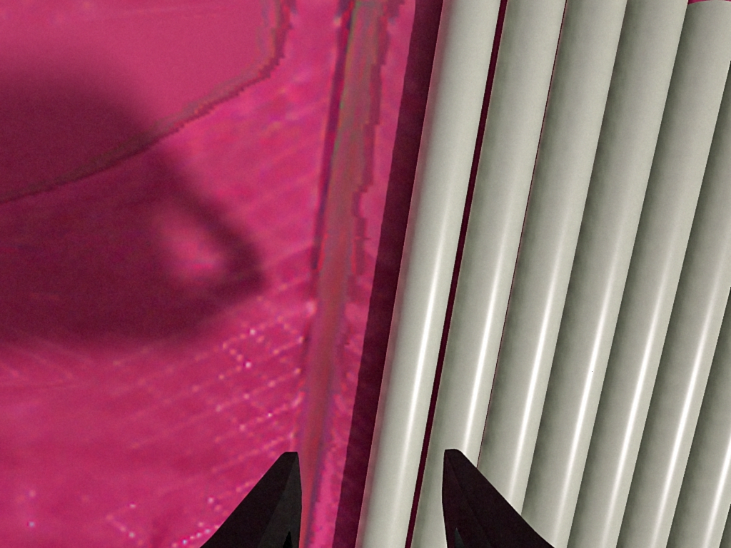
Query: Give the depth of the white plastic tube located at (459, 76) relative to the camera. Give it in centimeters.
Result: The white plastic tube located at (459, 76) sits about 15.3 cm away.
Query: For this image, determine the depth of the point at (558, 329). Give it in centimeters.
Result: It's about 16.8 cm away.
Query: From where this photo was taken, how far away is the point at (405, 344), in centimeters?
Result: 16.5 cm from the camera.
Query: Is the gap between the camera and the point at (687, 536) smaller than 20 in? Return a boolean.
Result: true
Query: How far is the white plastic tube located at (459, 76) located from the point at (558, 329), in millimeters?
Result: The distance is about 87 mm.
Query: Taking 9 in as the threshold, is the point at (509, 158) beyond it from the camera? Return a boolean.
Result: false
